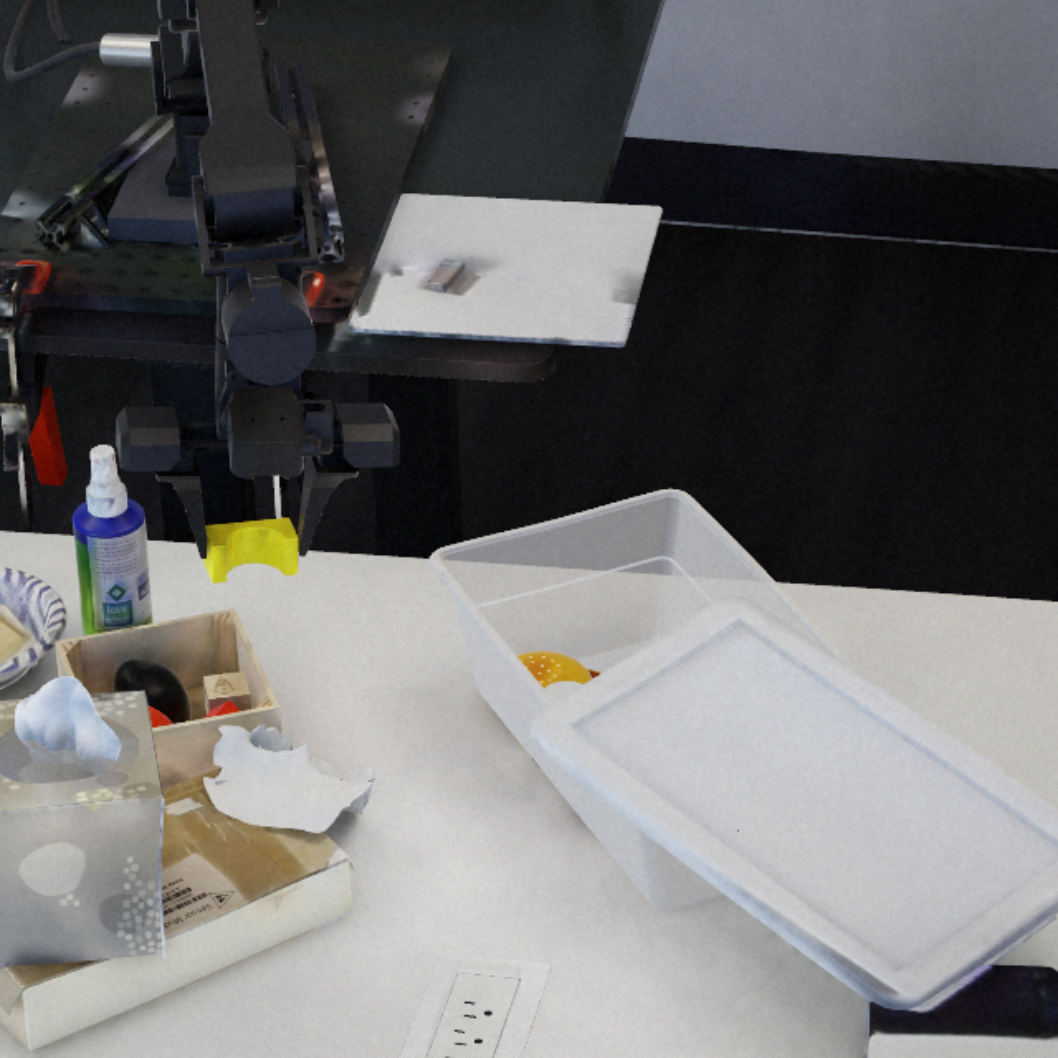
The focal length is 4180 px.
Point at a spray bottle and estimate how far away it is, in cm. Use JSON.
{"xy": [104, 544], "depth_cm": 293.2}
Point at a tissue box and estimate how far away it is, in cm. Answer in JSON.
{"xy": [104, 901], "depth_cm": 262.6}
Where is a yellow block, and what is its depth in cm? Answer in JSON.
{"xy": [245, 539], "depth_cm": 284.6}
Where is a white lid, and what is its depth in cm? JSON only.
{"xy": [726, 759], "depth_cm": 268.3}
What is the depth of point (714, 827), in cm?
263.7
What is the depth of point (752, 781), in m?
2.67
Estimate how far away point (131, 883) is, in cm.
262.0
